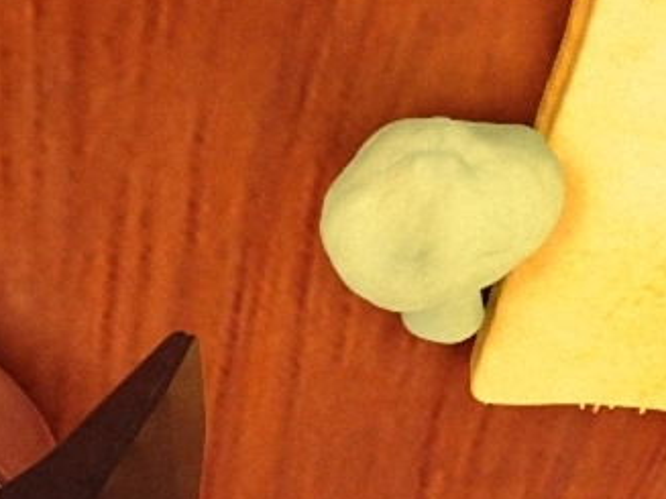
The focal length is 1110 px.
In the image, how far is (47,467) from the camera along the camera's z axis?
93 mm

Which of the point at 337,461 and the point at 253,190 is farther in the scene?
the point at 337,461

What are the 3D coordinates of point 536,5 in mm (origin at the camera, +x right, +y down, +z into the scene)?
(31, -37, 166)

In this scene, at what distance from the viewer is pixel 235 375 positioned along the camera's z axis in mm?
209

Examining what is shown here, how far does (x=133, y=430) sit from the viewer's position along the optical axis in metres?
0.100

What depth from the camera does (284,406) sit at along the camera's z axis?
0.696 feet

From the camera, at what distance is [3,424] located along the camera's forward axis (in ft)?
0.645

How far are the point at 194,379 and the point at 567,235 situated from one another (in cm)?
7.9

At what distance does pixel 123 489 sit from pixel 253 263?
0.101m

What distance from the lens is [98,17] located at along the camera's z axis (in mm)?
173

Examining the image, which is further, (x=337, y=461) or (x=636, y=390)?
(x=337, y=461)

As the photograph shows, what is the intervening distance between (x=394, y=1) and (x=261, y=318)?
0.064 m

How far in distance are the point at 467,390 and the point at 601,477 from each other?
1.40 inches

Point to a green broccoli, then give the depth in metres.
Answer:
(455, 214), 0.156 metres

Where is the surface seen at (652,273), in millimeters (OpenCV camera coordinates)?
(52, 4, 179)

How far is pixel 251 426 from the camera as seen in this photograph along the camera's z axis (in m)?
0.215

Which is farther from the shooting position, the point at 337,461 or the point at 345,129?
the point at 337,461

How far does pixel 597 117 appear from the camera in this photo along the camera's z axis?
0.164m
